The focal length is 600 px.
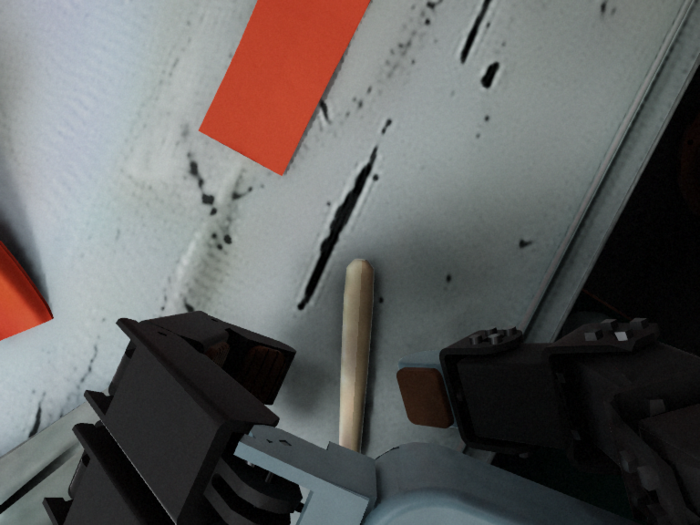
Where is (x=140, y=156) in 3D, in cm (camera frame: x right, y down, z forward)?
(-7.9, -4.0, 22.6)

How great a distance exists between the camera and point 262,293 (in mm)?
228

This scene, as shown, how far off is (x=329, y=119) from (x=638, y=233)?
616 mm

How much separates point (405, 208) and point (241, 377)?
0.273 feet

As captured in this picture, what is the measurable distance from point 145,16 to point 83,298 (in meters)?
0.11

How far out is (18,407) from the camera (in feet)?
0.81

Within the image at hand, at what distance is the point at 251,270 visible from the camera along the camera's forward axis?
22.7 centimetres

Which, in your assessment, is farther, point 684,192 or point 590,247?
point 684,192

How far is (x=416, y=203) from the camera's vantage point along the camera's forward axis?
216mm

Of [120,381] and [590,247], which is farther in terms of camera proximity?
[590,247]

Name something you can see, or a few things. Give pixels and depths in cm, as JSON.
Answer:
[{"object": "awl", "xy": [356, 393], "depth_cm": 22.1}, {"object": "orange fabric strip", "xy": [260, 94], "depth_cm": 21.7}]

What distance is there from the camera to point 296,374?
231 mm

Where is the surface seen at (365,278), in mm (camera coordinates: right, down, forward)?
(6, 6, 214)

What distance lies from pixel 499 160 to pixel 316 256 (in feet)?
0.24

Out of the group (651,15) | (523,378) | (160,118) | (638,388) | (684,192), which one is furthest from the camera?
(684,192)

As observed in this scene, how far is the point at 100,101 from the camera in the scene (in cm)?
22.5

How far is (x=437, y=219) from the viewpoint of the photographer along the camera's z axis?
216mm

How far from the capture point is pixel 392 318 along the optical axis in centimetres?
22.3
